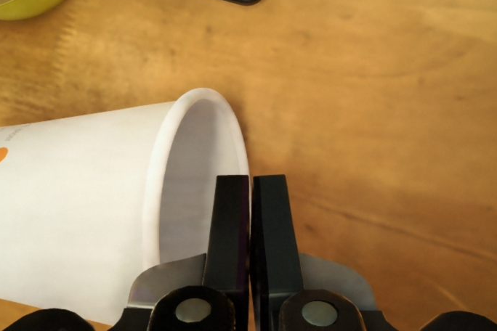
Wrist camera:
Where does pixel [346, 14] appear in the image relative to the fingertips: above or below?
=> Above
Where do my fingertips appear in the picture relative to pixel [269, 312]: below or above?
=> Above
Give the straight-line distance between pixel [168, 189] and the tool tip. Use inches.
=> About 4.7 in
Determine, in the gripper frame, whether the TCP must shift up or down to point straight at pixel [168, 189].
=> Down
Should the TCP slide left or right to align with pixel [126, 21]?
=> Left
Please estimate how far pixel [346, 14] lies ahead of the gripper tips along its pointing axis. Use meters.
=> About 0.120 m
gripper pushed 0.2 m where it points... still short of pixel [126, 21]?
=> No
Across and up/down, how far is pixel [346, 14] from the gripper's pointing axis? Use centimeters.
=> 4.1 cm right; 1.2 cm up
